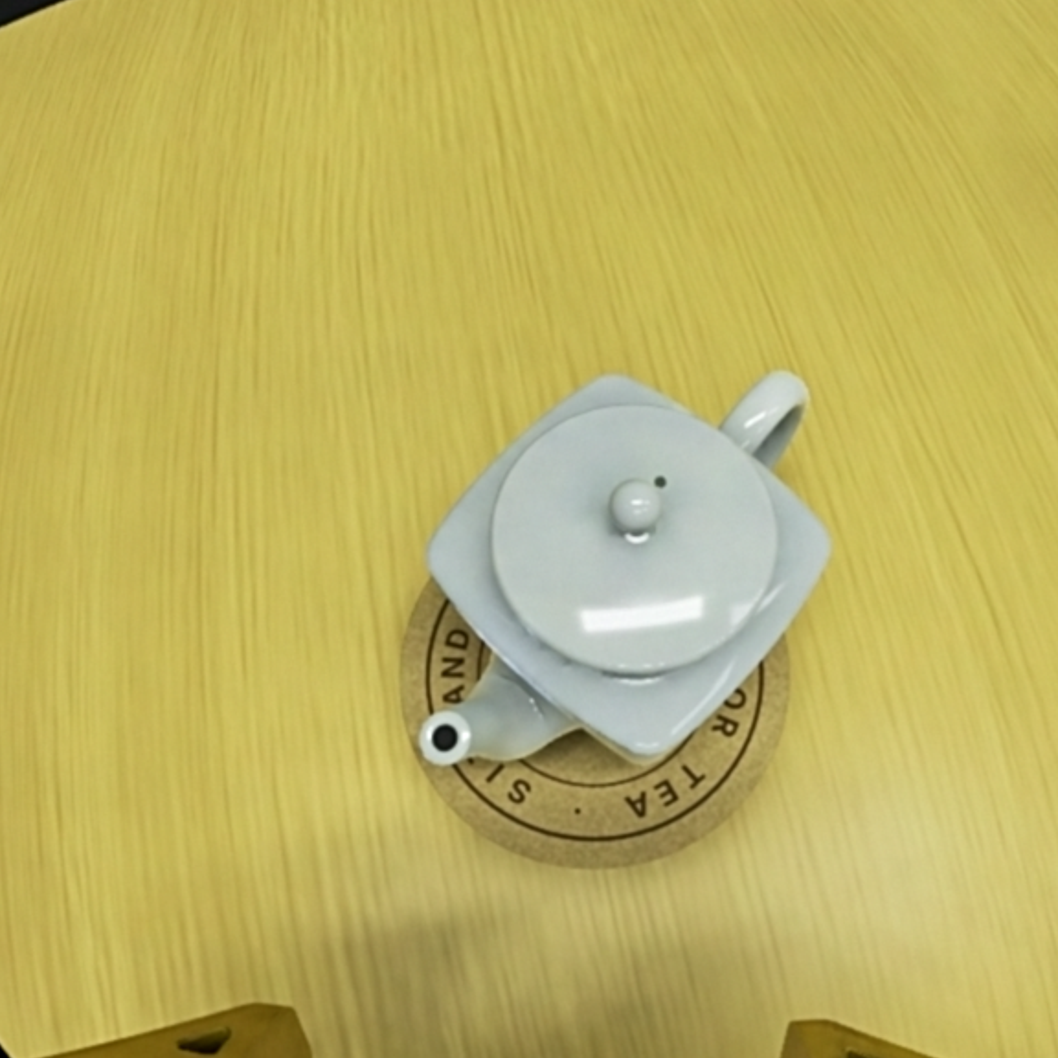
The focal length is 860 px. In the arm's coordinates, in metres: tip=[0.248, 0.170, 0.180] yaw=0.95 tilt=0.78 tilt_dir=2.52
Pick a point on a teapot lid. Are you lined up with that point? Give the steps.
Teapot lid: pixel (658, 579)
Spot straight below the gripper: (574, 962)
Offset right in the picture: about 0.018 m
Offset up in the picture: about 0.072 m
Picture right, in the arm's axes = (cos(yaw), sin(yaw)) = (cos(0.95), sin(0.95)) = (0.582, 0.813)
Picture up, in the arm's axes = (-sin(yaw), cos(yaw)) = (-0.813, 0.582)
Move = offset right * picture right + offset up * picture up = 0.018 * (0.582, 0.813) + 0.072 * (-0.813, 0.582) = (-0.048, 0.057) m
New position = tip + move = (0.248, 0.170) + (-0.048, 0.057) = (0.200, 0.227) m
Distance to move = sqrt((-0.048)^2 + 0.057^2) = 0.075 m
Lined up (within 0.02 m)? 0.075 >= 0.02, so no
